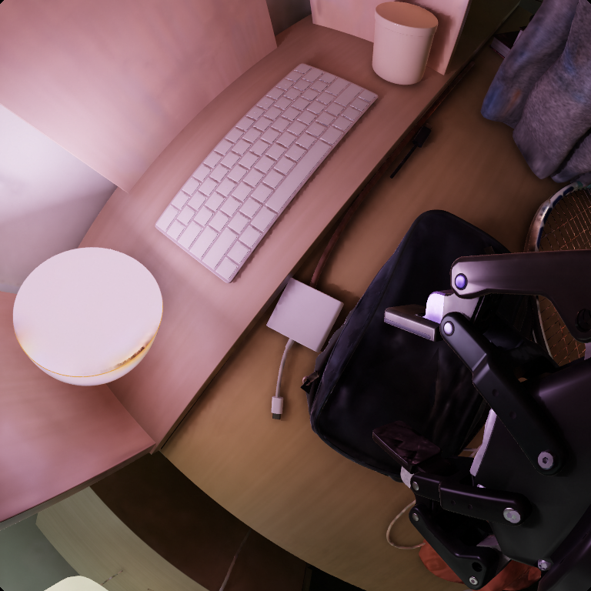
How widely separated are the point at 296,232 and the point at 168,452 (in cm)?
28.4

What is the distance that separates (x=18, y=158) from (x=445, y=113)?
20.11 inches

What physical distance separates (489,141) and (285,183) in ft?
0.889

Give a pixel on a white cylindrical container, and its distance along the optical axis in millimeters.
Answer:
(399, 48), 216 millimeters

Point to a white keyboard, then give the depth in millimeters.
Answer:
[229,181], 274 millimeters

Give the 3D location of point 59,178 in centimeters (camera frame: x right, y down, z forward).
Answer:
(-28.8, -14.3, 24.5)

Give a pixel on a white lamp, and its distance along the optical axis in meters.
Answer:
(83, 334), 0.186 meters

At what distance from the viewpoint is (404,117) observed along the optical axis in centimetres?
26.7

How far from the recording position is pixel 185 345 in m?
0.268

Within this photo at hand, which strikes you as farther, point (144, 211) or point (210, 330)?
point (144, 211)

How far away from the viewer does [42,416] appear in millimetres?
164

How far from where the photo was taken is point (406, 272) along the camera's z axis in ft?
0.754

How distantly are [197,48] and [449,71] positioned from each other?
12.92 inches

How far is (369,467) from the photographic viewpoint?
0.661ft

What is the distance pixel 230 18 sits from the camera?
0.712 feet

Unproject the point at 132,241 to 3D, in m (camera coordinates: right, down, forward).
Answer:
(-0.190, -0.063, 0.293)

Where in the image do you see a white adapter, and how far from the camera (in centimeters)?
[307, 303], 26.5 centimeters

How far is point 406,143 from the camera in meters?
0.278

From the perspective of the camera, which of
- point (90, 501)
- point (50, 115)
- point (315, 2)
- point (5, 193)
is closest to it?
point (50, 115)

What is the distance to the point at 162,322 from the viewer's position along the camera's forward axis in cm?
27.5

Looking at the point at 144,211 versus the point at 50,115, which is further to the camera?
the point at 144,211
